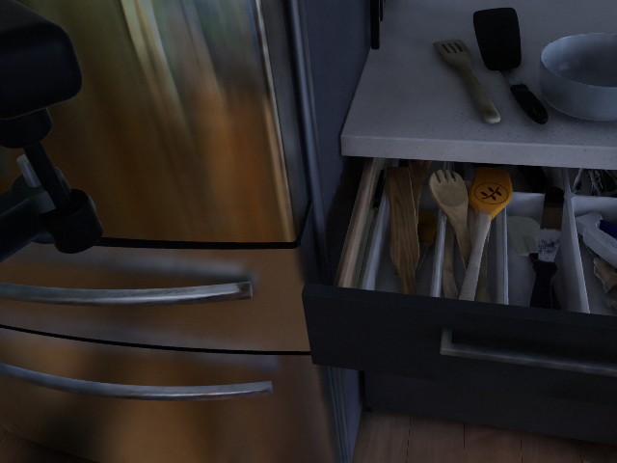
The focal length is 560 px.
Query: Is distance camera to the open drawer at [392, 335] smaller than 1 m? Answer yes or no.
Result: yes
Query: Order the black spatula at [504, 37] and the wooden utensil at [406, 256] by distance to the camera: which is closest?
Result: the wooden utensil
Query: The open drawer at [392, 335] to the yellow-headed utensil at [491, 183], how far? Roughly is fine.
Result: approx. 0.33 m
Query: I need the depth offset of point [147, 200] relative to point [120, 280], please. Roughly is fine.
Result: approx. -0.12 m
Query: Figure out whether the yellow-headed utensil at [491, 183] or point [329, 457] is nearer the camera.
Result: the yellow-headed utensil at [491, 183]
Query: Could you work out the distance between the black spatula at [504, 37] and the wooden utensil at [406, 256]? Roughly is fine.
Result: approx. 0.45 m
